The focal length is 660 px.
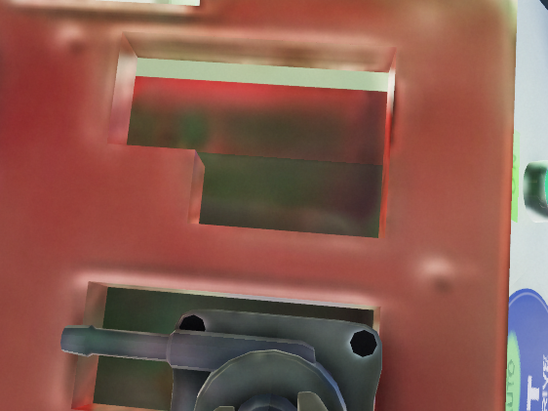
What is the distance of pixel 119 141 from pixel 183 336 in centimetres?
6.1

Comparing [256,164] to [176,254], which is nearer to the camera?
[176,254]

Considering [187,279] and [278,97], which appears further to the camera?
[278,97]

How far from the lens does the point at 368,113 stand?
220mm

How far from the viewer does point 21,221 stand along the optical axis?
0.501 ft

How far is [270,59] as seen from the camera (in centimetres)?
17.0

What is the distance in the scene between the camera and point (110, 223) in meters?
0.151

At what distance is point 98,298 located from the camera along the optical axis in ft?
0.515

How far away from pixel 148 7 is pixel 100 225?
0.055m

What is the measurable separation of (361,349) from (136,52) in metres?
0.097

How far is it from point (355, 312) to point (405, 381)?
0.066 metres

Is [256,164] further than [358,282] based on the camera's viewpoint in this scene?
Yes

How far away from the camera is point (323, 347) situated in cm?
13.0

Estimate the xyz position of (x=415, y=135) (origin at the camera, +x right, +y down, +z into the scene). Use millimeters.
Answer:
(33, -16, 152)

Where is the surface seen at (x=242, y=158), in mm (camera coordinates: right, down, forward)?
(-11, -16, 219)

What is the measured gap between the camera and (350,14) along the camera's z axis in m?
0.159

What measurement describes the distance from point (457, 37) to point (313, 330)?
78mm

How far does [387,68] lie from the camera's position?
0.169m

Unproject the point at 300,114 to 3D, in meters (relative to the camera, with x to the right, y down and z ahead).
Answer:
(0.009, -0.030, 0.221)

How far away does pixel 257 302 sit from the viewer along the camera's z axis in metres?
0.209

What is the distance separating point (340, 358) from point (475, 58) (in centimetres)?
7.8
